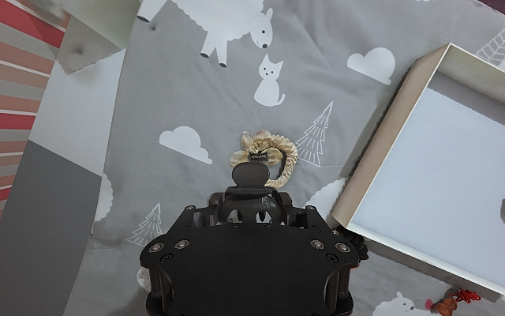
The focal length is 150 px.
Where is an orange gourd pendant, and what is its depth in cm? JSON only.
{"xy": [445, 307], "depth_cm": 24.5}
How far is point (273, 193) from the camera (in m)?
0.13
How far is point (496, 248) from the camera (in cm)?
23.6
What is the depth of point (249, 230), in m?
0.08
